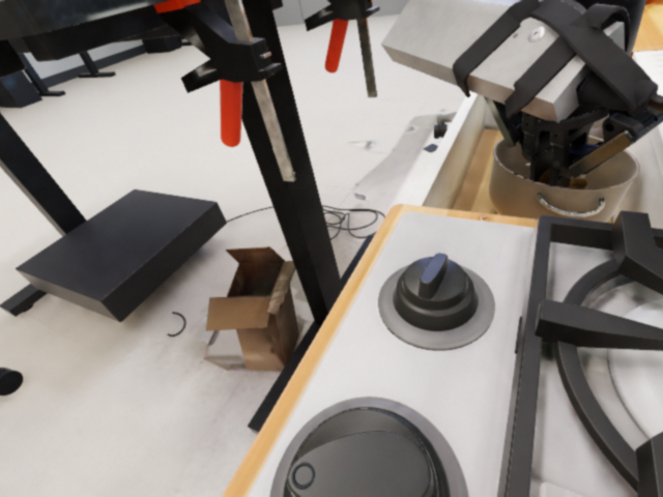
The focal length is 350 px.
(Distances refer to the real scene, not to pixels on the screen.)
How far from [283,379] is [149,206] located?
81.6cm

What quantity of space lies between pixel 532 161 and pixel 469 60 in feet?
0.56

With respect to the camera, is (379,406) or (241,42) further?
(241,42)

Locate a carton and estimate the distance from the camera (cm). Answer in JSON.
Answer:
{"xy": [259, 287], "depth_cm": 86.2}

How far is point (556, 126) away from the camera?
0.16 metres

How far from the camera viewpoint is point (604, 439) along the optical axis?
0.09m

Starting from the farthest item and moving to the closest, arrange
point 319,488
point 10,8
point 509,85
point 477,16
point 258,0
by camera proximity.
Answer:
point 258,0
point 10,8
point 477,16
point 509,85
point 319,488

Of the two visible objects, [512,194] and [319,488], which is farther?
[512,194]

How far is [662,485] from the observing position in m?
0.08

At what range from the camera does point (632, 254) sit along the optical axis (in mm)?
129

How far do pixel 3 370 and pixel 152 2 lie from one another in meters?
1.07

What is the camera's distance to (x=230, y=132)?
40.8 cm

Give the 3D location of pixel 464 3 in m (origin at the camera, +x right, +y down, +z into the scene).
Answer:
(0.075, -0.138, 0.195)

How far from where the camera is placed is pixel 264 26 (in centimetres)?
47.7

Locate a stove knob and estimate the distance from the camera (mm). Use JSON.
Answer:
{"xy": [434, 292], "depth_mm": 138}

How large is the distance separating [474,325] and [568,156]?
0.704ft

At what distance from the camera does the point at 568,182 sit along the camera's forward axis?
0.31 metres

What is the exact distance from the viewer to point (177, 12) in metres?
0.34

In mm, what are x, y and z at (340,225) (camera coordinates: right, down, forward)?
(32, -78, 1195)
